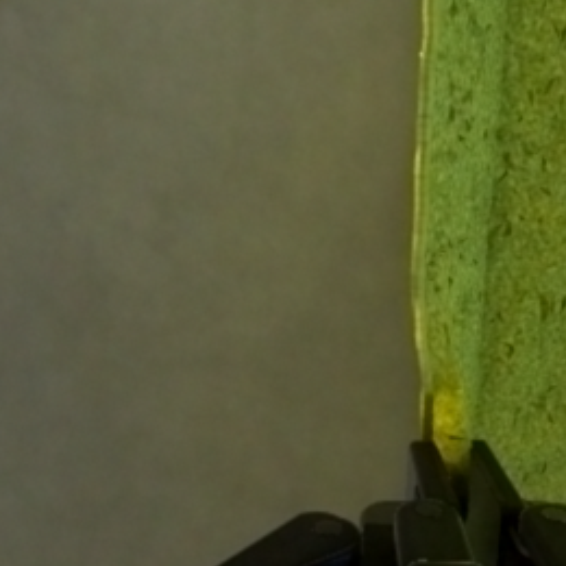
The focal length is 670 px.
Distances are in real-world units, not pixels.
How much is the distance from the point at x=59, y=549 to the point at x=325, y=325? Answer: 15.3 cm
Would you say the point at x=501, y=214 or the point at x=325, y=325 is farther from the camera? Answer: the point at x=325, y=325
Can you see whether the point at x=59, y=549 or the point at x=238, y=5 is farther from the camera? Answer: the point at x=59, y=549
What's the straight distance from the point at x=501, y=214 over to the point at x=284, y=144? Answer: 8.6 cm
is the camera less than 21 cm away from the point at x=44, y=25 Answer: no
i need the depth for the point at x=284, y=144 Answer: 26.0 cm
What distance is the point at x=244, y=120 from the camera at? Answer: 26.0 cm
